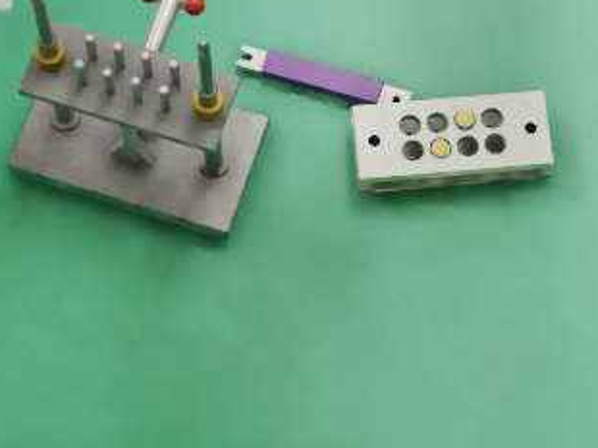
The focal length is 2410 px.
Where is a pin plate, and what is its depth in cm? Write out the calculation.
Pixel: (112, 78)
Edges: (32, 55), (227, 115)
Apparent size = sqrt((227 - 32)^2 + (115 - 55)^2) = 204 px
True size ≈ 14.5 cm
Depth = focal length * true size / apparent size = 2410 * 14.5 / 204 = 171.3 cm
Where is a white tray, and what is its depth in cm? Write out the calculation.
Pixel: (531, 155)
Edges: (354, 149), (549, 133)
Apparent size = sqrt((549 - 354)^2 + (149 - 133)^2) = 196 px
True size ≈ 14.9 cm
Depth = focal length * true size / apparent size = 2410 * 14.9 / 196 = 183.2 cm
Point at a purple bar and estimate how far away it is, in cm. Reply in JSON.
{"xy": [292, 70], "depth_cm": 187.0}
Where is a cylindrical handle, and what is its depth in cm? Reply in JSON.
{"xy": [170, 2], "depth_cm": 178.2}
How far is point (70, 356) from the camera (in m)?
1.786
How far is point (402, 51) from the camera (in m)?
1.894
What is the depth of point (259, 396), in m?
1.781
